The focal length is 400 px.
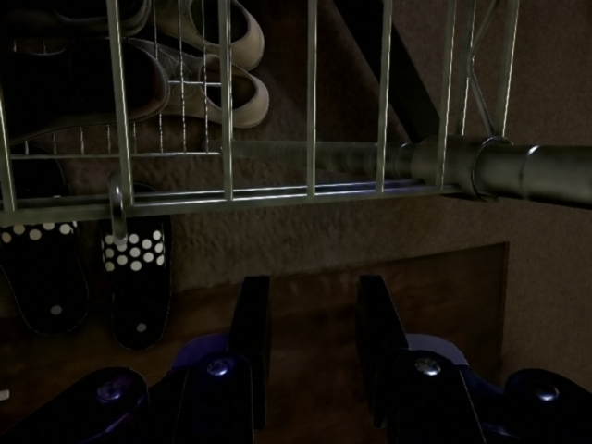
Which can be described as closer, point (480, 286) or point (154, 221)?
point (154, 221)

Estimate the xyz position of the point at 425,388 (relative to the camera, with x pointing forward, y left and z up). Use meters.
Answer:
(0.072, -0.023, -0.030)

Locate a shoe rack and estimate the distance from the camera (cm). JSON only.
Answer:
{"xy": [571, 166], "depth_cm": 13.4}

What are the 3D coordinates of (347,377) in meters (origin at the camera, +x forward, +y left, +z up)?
(0.935, -0.119, -0.360)

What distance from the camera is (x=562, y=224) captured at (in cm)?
114.5

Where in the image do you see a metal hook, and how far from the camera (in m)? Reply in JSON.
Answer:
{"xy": [115, 191], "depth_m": 0.116}

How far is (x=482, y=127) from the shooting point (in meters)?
0.952

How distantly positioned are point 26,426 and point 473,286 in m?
1.116

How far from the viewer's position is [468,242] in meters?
1.004

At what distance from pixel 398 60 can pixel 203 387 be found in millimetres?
786

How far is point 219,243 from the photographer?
0.741 m

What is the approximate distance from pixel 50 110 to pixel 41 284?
1.065 feet

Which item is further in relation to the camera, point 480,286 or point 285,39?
point 480,286

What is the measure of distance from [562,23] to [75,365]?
1304mm

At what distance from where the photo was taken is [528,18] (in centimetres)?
94.9

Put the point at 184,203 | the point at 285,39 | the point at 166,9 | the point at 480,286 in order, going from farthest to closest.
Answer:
the point at 480,286, the point at 285,39, the point at 166,9, the point at 184,203

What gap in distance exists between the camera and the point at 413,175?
0.199 m

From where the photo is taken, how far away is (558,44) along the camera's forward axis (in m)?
1.005

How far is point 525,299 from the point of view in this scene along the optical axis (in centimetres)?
113.9
